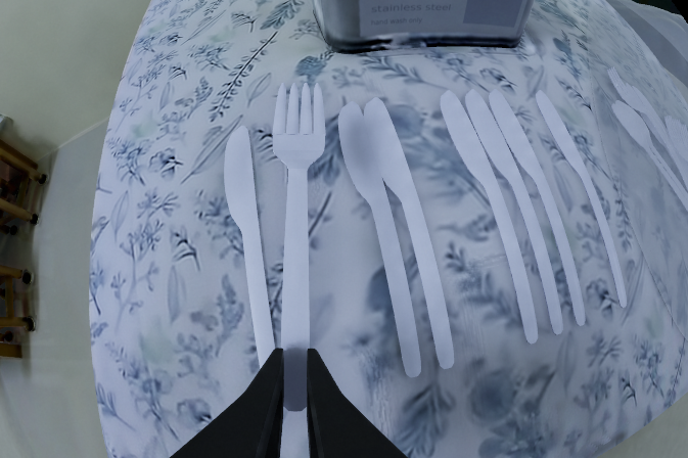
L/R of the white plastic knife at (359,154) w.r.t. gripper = Right.
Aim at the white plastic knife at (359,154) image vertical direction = Up.
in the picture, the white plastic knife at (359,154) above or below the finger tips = Above.
